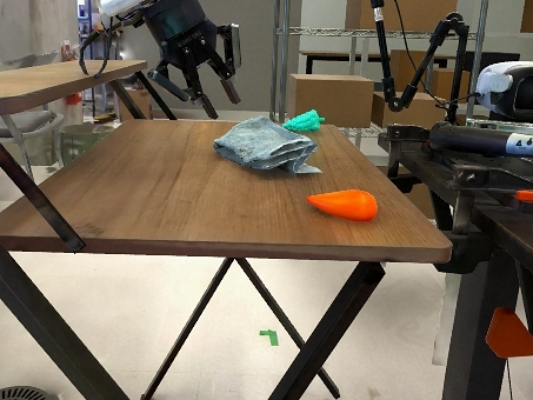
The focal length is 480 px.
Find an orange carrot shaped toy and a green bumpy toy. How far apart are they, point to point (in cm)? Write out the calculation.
Orange carrot shaped toy: pixel (358, 210), depth: about 49.8 cm
Green bumpy toy: pixel (311, 122), depth: about 94.0 cm
Gap in the image plane: about 11.4 cm
Depth gap = 94.0 - 49.8 = 44.2 cm
Distance = sqrt(gap in the image plane^2 + depth gap^2) = sqrt(11.4^2 + 44.2^2) = 45.6 cm
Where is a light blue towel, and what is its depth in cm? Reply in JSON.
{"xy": [242, 139], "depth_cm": 73.0}
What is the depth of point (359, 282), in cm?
45.8
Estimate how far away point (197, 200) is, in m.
0.554
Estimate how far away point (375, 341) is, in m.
1.463
